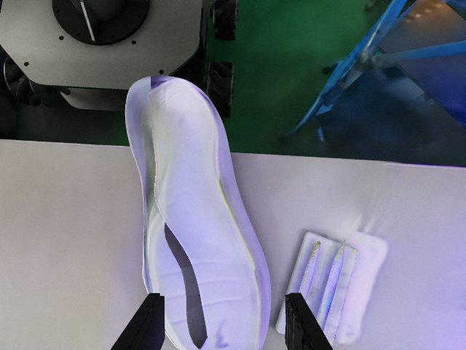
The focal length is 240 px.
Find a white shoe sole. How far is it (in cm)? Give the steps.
Pixel: (194, 197)
Opposite edges: (144, 219), (244, 208)
Size in the image = √((244 − 144)² + (219 − 208)²) = 101 px
Physical size ≈ 8.7 cm
Distance from the camera = focal length × physical size / size in the image = 240 × 8.7 / 101 = 20.7 cm
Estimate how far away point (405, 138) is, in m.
0.942
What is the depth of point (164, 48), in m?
0.625
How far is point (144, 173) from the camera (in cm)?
20.8
